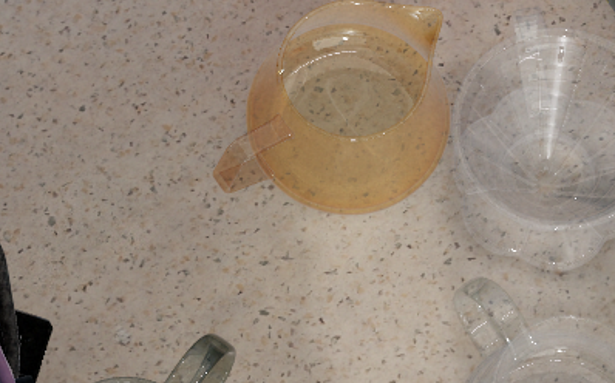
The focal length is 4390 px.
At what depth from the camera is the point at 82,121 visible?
225.0cm

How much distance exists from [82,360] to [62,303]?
32 millimetres

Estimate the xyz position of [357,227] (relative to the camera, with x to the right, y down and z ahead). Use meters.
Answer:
(0.026, 0.018, 2.235)

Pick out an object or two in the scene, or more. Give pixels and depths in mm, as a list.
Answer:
- clear orange coffee server [306, 115]: 2250 mm
- clear dripper [600, 128]: 2211 mm

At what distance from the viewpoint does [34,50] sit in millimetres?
2262

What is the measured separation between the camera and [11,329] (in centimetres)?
188.6

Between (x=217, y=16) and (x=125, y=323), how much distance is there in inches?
6.80

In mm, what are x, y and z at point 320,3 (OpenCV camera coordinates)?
(7, -97, 2275)

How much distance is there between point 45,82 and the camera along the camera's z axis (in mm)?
2257

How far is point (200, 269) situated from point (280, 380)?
0.071 m

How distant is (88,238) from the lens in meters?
2.230

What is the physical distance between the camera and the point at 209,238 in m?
2.231

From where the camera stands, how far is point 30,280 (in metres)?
2.221

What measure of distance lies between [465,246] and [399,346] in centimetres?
6.4

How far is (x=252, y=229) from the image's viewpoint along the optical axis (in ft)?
7.328
